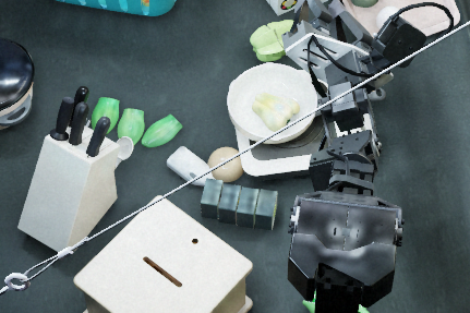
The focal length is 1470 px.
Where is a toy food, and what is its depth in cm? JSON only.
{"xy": [266, 109], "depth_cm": 190.6}
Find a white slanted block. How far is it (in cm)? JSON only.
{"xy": [59, 175], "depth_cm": 177.5}
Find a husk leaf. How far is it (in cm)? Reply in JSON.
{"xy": [125, 128], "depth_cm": 193.0}
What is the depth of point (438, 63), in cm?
202.9
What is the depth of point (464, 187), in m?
1.917
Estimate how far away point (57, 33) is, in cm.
202.7
